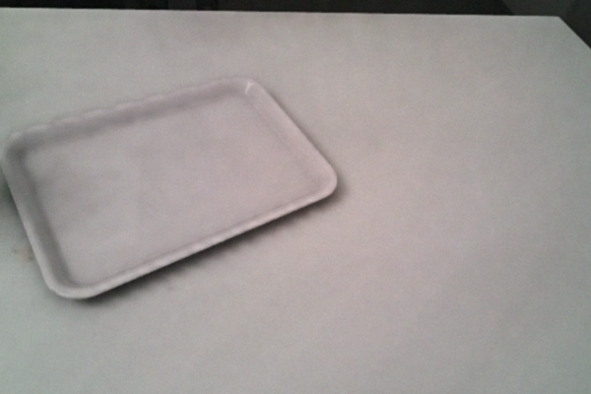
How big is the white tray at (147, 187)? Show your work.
Real size ≈ 25.8 cm
Edges: (23, 225), (293, 123)
Size in the image = √((293 - 23)² + (225 - 123)²) = 289 px
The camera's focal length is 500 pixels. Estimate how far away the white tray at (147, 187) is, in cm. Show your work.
Depth = focal length · real size / size in the image = 500 · 25.8 / 289 = 44.6 cm
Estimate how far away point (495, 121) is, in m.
0.607
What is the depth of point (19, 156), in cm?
44.1
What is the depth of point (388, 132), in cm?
55.9
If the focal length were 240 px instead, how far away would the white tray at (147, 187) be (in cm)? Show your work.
Depth = focal length · real size / size in the image = 240 · 25.8 / 289 = 21.4 cm
